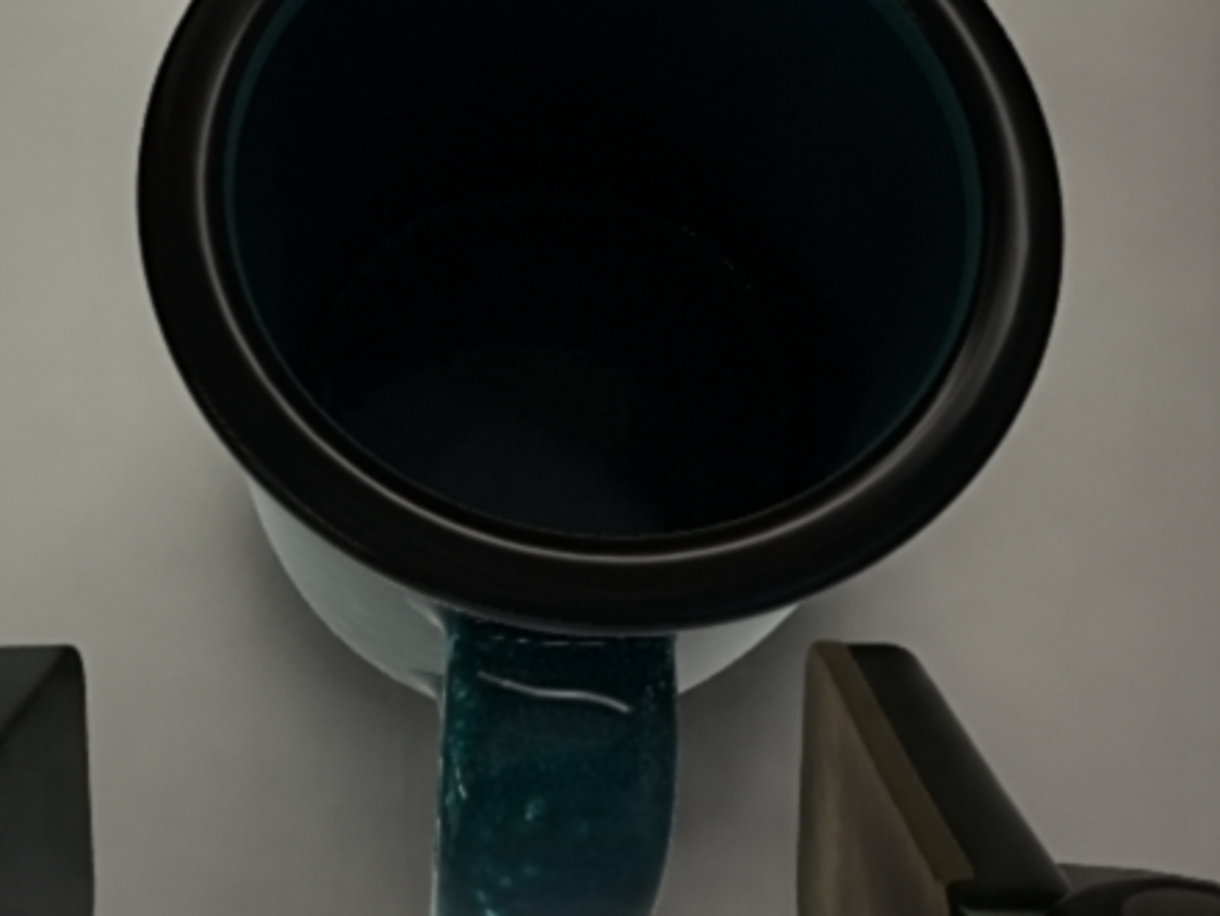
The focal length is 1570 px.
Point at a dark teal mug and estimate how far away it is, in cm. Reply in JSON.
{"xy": [623, 114], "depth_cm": 24.0}
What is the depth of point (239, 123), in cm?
17.7
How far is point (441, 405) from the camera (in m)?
0.247
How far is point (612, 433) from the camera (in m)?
0.247
